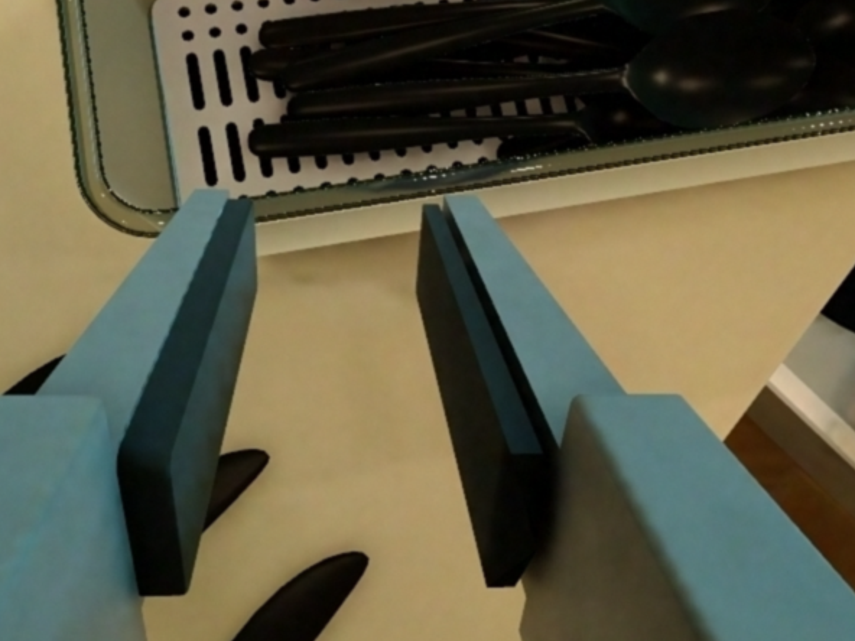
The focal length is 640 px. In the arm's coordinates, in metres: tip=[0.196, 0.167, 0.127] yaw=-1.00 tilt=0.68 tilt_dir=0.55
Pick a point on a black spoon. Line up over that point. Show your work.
Black spoon: at (682, 80)
Spot straight below the gripper: (325, 346)
Offset right in the image ~ 0.100 m
Offset up in the image ~ 0.074 m
Image right, in the arm's axes = (cos(yaw), sin(yaw)) = (cos(-1.00), sin(-1.00)) = (0.540, -0.841)
Image up, in the arm's axes = (-sin(yaw), cos(yaw)) = (0.841, 0.540)
Move = offset right * image right + offset up * image up = 0.100 * (0.540, -0.841) + 0.074 * (0.841, 0.540) = (0.116, -0.044) m
New position = tip + move = (0.196, 0.167) + (0.116, -0.044) = (0.312, 0.123) m
Distance to move = sqrt(0.116**2 + (-0.044)**2) = 0.124 m
Lined up before moving (within 0.02 m)? 0.124 >= 0.02, so no
